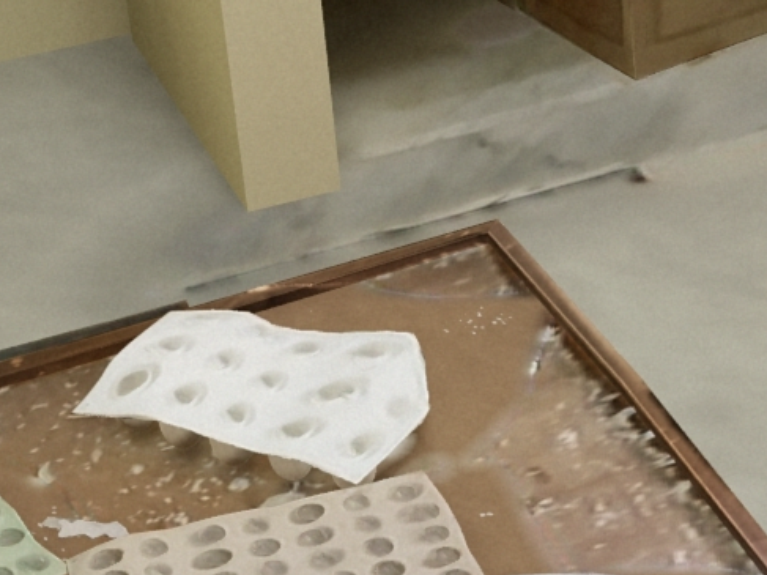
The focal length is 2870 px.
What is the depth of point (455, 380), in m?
2.597
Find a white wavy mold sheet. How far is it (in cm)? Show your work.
Location: (227, 382)
Opposite edges: (102, 375), (425, 417)
Size in pixels = sqrt((425 - 102)^2 + (417 - 375)^2) = 326 px
Physical size ≈ 29.5 cm
Depth = focal length * physical size / size in pixels = 2870 * 29.5 / 326 = 259.7 cm
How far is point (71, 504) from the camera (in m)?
2.458
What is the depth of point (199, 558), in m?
2.343
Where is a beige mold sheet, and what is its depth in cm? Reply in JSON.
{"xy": [394, 563], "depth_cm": 233.6}
